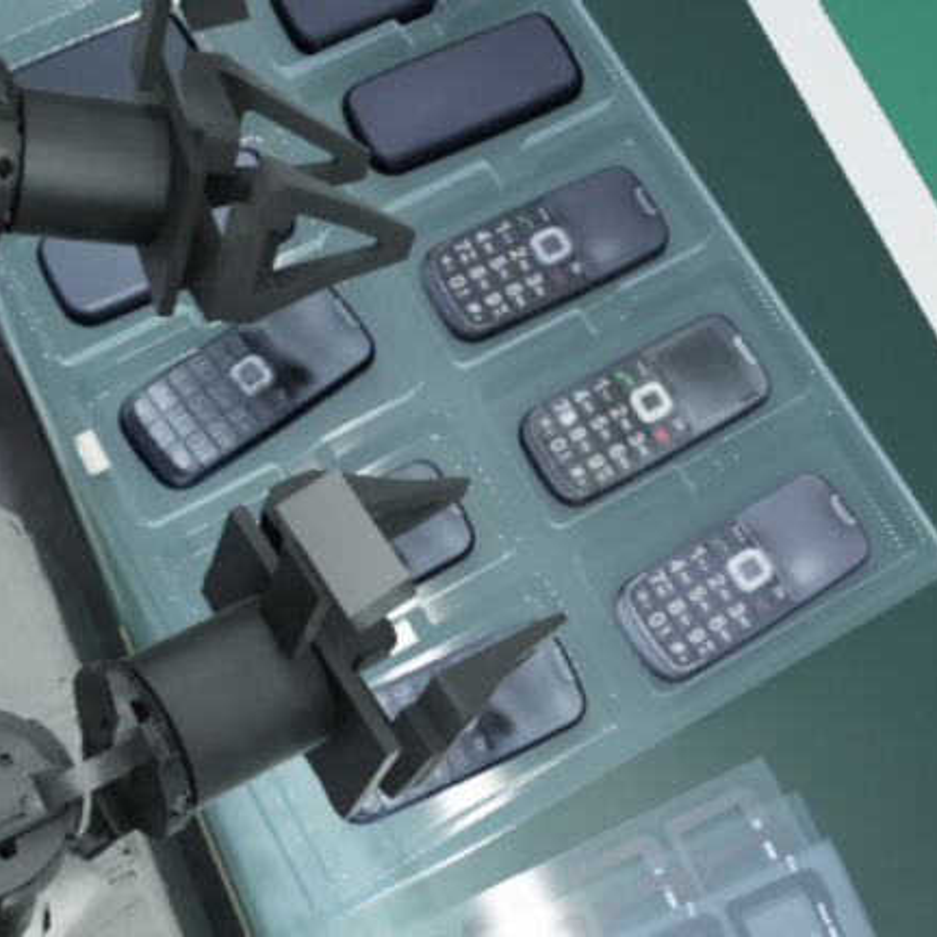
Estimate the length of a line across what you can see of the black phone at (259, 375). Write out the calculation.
Real span ≈ 12.2 cm
Edge pixels: (137, 457), (355, 312)
Span in pixels = √((355 − 137)² + (457 − 312)²) = 262 px
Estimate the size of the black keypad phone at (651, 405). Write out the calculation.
Real span ≈ 12.1 cm
Edge pixels: (533, 471), (752, 349)
Span in pixels = √((752 − 533)² + (471 − 349)²) = 251 px
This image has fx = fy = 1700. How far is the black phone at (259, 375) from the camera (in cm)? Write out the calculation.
Distance from the camera = focal length × real span ÷ span in pixels = 1700 × 12.2 ÷ 262 = 79.2 cm
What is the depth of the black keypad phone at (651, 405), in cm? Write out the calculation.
Distance from the camera = focal length × real span ÷ span in pixels = 1700 × 12.1 ÷ 251 = 82.0 cm
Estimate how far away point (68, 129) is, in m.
0.637
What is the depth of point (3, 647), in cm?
127.4
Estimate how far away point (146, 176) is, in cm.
65.0
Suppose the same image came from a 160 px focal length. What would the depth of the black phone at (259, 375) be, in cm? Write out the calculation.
Distance from the camera = focal length × real span ÷ span in pixels = 160 × 12.2 ÷ 262 = 7.5 cm
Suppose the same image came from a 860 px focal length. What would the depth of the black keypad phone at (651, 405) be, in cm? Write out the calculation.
Distance from the camera = focal length × real span ÷ span in pixels = 860 × 12.1 ÷ 251 = 41.5 cm
